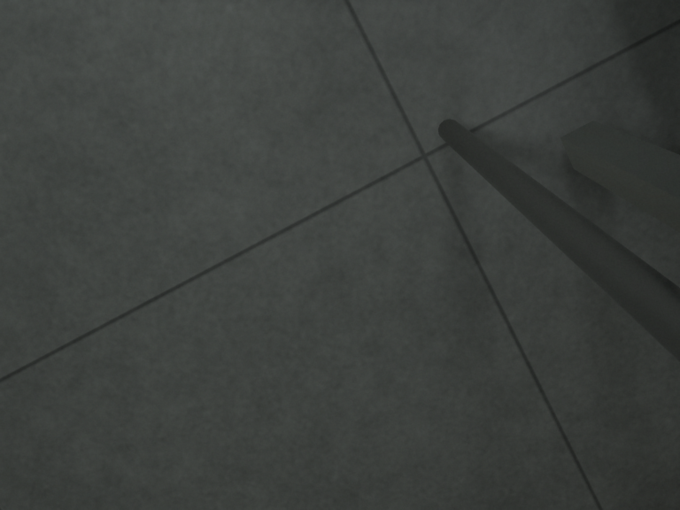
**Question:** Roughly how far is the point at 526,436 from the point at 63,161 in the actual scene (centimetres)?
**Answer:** Just about 57.9 centimeters.

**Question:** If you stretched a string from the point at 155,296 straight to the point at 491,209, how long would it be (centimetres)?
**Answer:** They're about 35.8 centimeters apart.

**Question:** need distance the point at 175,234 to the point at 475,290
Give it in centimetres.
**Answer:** It comes to 31.7 centimeters.

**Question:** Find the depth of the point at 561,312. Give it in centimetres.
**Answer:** Maybe 82.5 centimeters.

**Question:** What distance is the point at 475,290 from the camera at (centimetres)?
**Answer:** Estimated at 81.2 centimeters.

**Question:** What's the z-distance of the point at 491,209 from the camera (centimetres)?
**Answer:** Its depth is about 78.4 centimeters.

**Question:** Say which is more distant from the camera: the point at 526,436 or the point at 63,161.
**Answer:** The point at 526,436.

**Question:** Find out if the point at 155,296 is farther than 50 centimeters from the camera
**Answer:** Yes.

